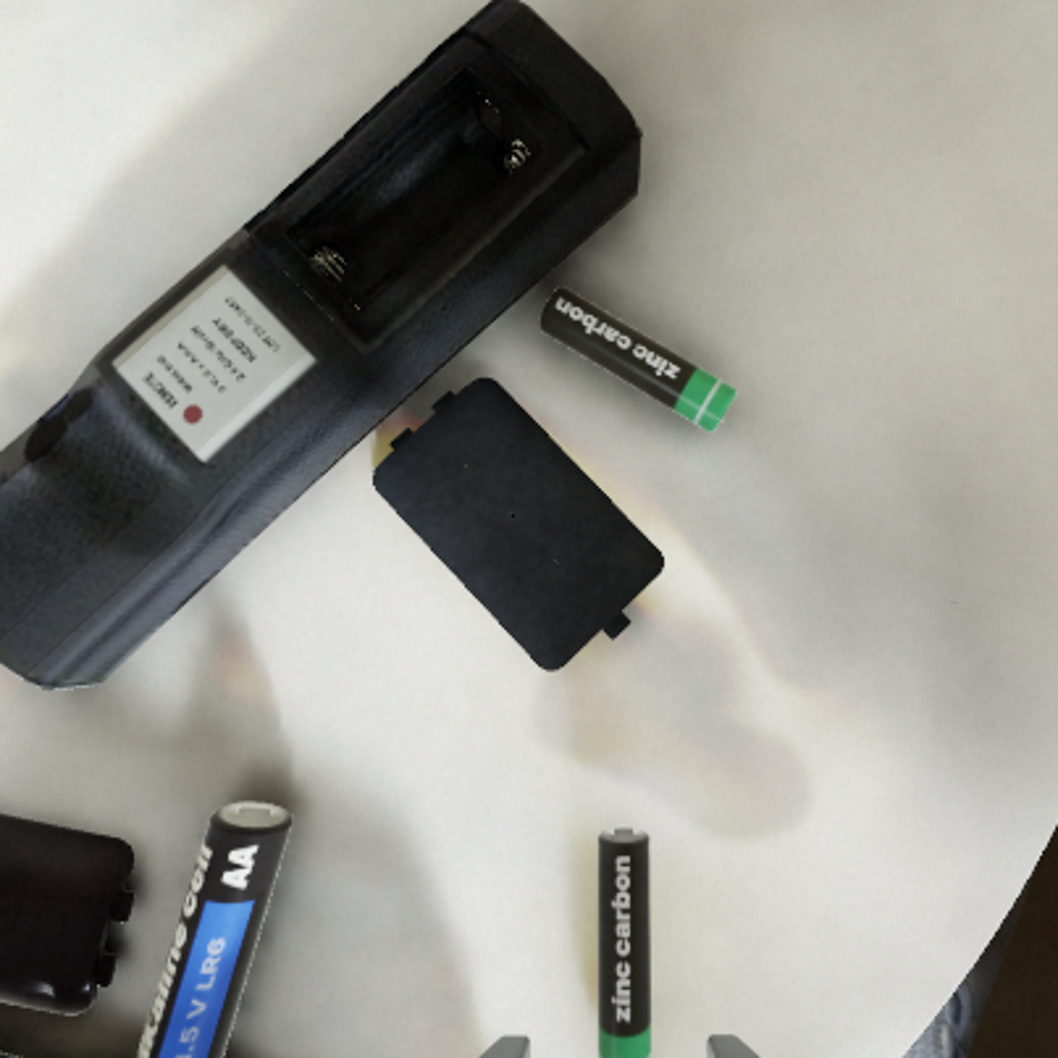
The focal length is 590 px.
### How long is it, the matte black battery cover at column 444, row 492? Tell me briefly.
Approximately 61 mm.

### Quick check: width of the matte black battery cover at column 444, row 492? Tell me briefly.
Probably around 35 mm.

### Depth estimate for the matte black battery cover at column 444, row 492, please. Tell me briefly.
About 123 mm from the camera.

